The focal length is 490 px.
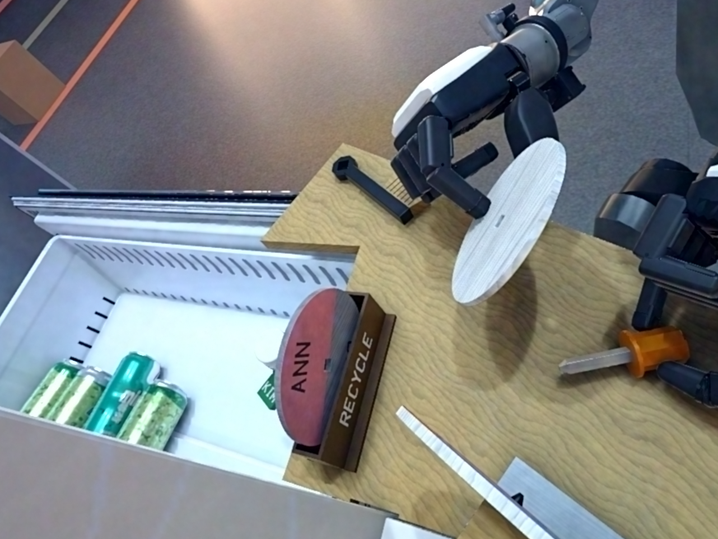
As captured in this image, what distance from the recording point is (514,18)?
434 mm

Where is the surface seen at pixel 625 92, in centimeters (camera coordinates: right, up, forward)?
(84.1, 55.8, 149.8)

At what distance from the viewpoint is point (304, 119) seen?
208.4cm

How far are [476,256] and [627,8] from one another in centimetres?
183.9

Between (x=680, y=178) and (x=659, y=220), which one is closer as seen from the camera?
(x=659, y=220)

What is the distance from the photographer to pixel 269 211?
599 millimetres

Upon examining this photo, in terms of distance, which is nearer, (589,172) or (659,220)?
(659,220)

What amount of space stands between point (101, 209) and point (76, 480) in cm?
70.1

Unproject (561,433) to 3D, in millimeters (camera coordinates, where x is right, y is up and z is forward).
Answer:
(142, -115, 338)

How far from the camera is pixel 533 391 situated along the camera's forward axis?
359 mm

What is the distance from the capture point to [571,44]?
42.5 centimetres

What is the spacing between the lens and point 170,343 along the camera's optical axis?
0.867 metres

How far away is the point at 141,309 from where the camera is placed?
3.083 feet

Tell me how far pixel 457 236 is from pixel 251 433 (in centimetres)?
45.1

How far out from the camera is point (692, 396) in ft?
0.971

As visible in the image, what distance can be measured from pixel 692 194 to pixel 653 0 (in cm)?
184.2

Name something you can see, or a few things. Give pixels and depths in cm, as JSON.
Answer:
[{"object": "disc", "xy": [525, 206], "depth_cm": 28.5}, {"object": "green drink can", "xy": [153, 422], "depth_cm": 71.7}, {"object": "hand brush", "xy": [399, 200], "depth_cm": 48.2}, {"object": "recycling box", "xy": [371, 332], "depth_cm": 41.2}]

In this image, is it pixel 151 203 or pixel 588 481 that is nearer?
pixel 588 481
